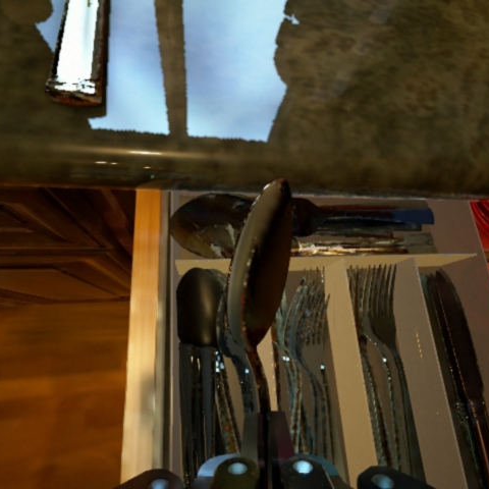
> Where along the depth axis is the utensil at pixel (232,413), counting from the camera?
0.229 meters
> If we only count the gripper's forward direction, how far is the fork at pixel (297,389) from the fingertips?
0.123 meters
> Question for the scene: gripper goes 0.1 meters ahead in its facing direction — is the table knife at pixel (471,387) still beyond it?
yep
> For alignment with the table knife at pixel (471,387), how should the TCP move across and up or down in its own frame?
0.192 meters to the right; 0.030 meters down
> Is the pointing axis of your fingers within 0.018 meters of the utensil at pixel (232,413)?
nope
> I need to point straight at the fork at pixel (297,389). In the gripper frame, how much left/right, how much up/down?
0.030 meters to the right; 0.020 meters down
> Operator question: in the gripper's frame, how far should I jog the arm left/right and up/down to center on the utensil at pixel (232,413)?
0.022 meters to the left; 0.035 meters down
